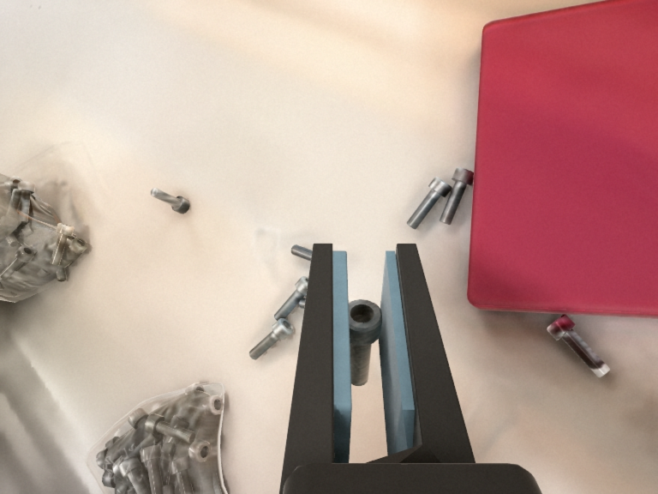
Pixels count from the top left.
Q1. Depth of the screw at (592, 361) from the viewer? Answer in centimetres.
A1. 21.4 centimetres

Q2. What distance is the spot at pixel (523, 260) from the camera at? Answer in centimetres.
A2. 22.9 centimetres

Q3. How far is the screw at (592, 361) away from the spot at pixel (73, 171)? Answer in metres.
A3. 0.346 metres

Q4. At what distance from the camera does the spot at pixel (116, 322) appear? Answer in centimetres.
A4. 33.7 centimetres

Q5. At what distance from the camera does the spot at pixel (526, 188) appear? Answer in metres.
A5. 0.236 metres

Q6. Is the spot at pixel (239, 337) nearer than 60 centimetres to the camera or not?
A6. yes

